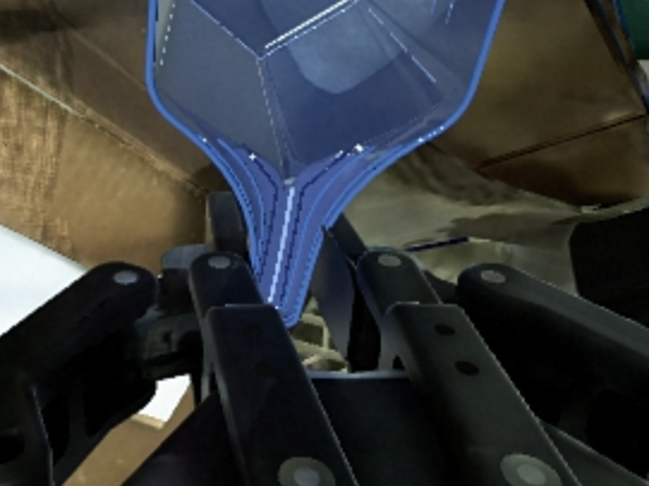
Query: What depth would a depth sensor at the camera report for the point at column 525, row 319?
Result: 12.4 cm
Query: What's the length of the vector from the point at column 96, row 269 to the point at column 120, row 475?
Result: 20.8 cm
Query: Tell which is farther away: the point at column 120, row 475 or the point at column 96, row 269.
Result: the point at column 120, row 475
Query: I need the actual distance from the point at column 456, row 480 to the point at column 58, row 389, not the on-screen one.
Result: 5.6 cm
